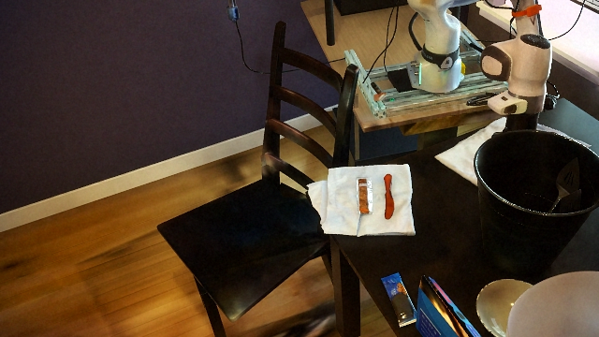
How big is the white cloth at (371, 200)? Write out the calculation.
Physical size ≈ 27.4 cm
Opposite edges: (311, 202), (410, 199)
Size in pixels = √((410 - 311)² + (202 - 199)²) = 99 px
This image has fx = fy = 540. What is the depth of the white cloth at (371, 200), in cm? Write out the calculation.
Distance from the camera = focal length × physical size / size in pixels = 540 × 27.4 / 99 = 149.5 cm
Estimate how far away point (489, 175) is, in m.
1.299
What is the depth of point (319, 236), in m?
1.835
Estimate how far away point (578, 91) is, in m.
2.459
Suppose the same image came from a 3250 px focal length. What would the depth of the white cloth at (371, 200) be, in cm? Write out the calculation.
Distance from the camera = focal length × physical size / size in pixels = 3250 × 27.4 / 99 = 899.5 cm
